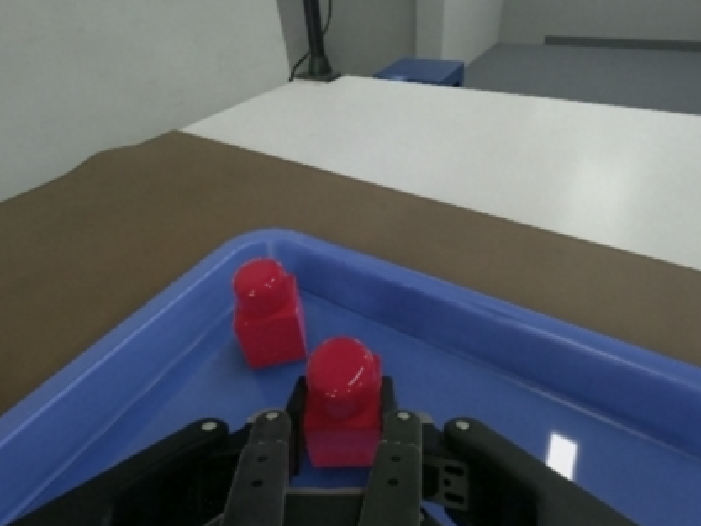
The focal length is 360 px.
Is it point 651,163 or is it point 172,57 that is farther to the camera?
point 172,57

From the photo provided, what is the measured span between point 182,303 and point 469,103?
1.551 ft

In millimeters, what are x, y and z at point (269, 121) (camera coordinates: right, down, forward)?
(-114, -212, 505)

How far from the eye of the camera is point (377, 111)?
0.50m

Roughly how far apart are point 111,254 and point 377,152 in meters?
0.28

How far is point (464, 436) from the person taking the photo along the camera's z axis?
0.11 meters

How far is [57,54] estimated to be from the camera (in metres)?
0.82

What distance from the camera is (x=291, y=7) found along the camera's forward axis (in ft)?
4.97

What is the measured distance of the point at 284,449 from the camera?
0.10m

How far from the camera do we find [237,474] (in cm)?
9.3

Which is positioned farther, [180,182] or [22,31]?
[22,31]

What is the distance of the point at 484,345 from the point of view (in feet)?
0.65

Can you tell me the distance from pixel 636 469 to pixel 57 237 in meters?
0.43

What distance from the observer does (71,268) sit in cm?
29.8

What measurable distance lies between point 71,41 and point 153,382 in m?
1.02

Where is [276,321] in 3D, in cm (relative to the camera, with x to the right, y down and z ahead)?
(-3.6, 2.7, 18.9)

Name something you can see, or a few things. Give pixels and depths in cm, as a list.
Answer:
- red block (332, 402): 13.8 cm

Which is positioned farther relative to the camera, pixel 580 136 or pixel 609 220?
pixel 580 136
